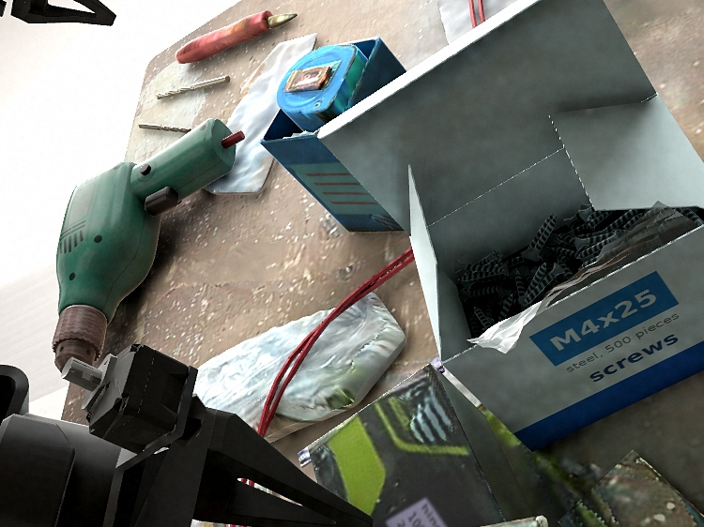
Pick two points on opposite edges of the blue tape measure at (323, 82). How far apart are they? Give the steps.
Real size ≈ 5.5 cm
Endpoints: (289, 117), (358, 48)
Apparent size = sqrt((358 - 289)^2 + (117 - 48)^2) = 98 px
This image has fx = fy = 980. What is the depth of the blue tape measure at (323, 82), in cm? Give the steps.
Distance from the camera = focal length * real size / apparent size = 980 * 5.5 / 98 = 55.0 cm
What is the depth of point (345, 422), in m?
0.459
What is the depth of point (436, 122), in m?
0.416
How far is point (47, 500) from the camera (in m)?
0.350
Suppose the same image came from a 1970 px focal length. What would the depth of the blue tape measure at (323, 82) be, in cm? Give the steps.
Distance from the camera = focal length * real size / apparent size = 1970 * 5.5 / 98 = 110.6 cm
